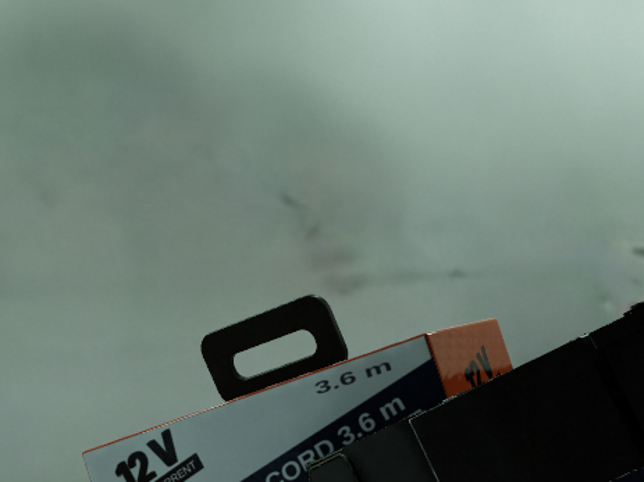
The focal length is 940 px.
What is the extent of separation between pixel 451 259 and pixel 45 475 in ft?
1.115

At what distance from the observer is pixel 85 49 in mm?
648

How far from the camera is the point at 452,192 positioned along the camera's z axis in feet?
2.438

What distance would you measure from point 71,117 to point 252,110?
0.122 m

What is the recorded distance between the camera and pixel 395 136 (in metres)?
0.726

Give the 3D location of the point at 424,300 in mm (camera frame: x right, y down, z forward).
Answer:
(82, 48, 736)

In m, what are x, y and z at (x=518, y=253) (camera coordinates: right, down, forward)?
(0.162, 0.010, 0.765)

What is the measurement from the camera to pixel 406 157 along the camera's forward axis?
729mm

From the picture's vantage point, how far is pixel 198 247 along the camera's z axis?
67.3 cm

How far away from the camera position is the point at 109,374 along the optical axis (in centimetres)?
65.2

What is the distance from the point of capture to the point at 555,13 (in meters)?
0.775

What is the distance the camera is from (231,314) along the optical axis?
0.681 metres

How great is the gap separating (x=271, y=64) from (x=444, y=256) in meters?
0.196

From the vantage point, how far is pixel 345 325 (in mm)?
712

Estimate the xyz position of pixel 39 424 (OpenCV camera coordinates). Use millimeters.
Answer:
(-187, 124, 636)
